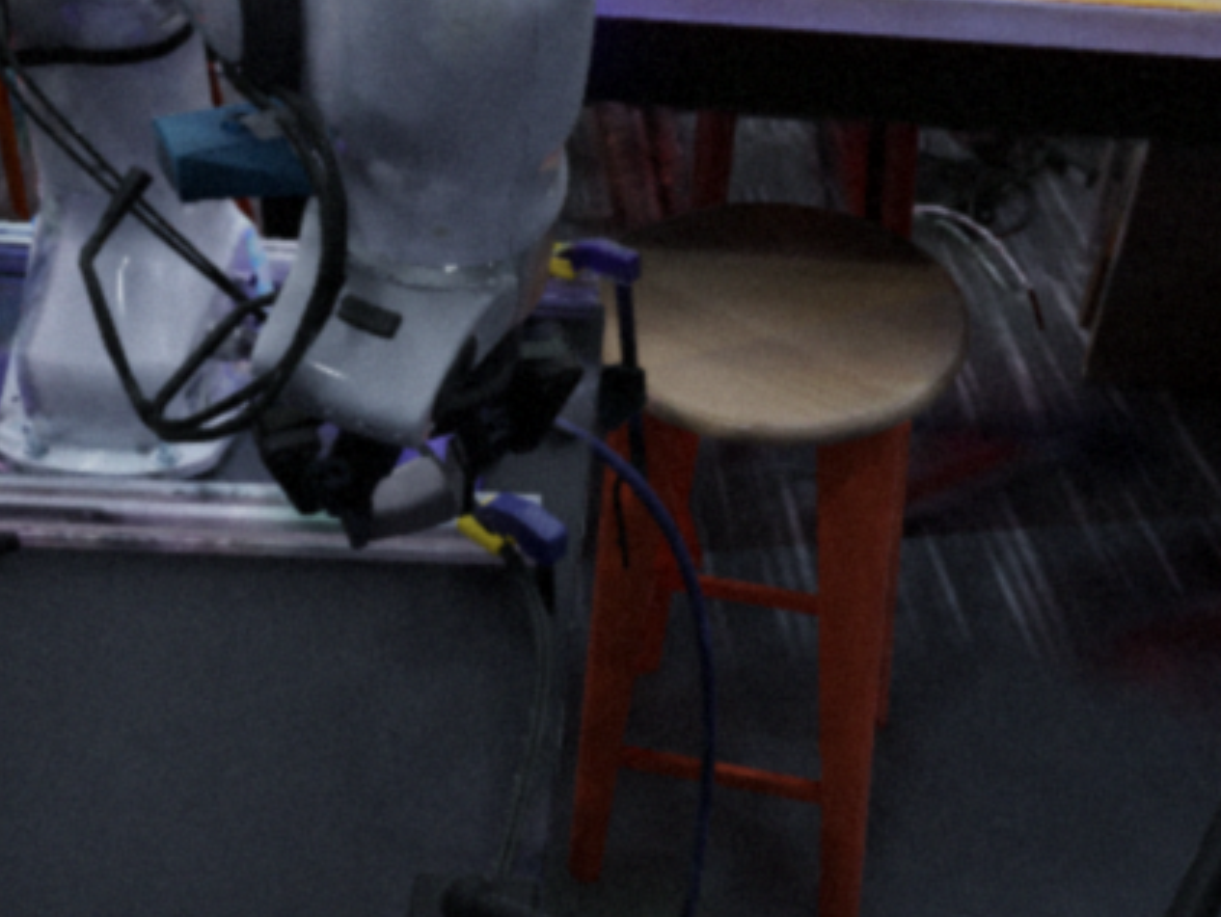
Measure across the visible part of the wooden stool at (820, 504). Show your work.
Real span ≈ 62.9 cm
Endpoints: (785, 202), (862, 853)
Span in pixels = √((862 − 785)² + (853 − 202)²) = 656 px
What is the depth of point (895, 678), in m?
1.996
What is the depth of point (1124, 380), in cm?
242.7
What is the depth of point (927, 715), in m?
1.954
